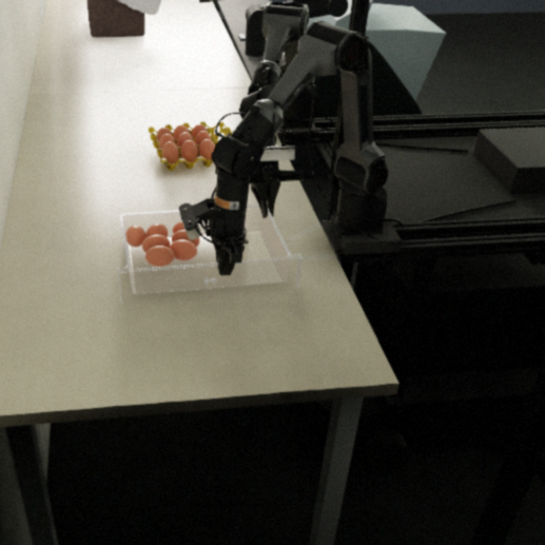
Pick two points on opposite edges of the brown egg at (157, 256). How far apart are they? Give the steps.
Actual span ≈ 5.8 cm
Opposite edges: (145, 256), (174, 256)
Span in pixels = 174 − 145 = 29 px
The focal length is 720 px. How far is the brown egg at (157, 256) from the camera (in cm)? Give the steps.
Distance = focal length × actual span / span in pixels = 720 × 5.8 / 29 = 144.0 cm
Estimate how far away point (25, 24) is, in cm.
223.4
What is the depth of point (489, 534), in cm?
134.2
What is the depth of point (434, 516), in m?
1.901
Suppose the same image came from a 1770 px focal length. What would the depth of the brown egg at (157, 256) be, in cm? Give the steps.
Distance = focal length × actual span / span in pixels = 1770 × 5.8 / 29 = 354.0 cm
